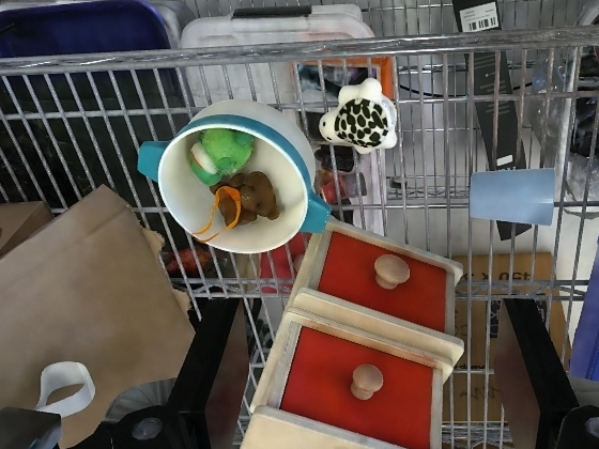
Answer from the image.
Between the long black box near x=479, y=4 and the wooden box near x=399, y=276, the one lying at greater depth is the long black box.
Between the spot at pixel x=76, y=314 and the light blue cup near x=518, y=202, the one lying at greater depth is the spot at pixel x=76, y=314.
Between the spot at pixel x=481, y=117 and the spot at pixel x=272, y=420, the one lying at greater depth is the spot at pixel x=481, y=117.
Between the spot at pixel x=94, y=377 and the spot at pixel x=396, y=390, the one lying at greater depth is the spot at pixel x=94, y=377.
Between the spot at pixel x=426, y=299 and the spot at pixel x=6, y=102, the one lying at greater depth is the spot at pixel x=6, y=102.
